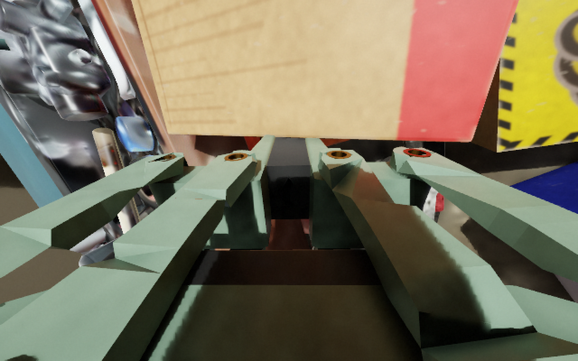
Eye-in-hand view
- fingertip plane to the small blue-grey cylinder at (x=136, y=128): 9.7 centimetres.
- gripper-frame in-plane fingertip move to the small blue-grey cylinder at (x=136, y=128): Left: 16.8 centimetres; down: 1.0 centimetres.
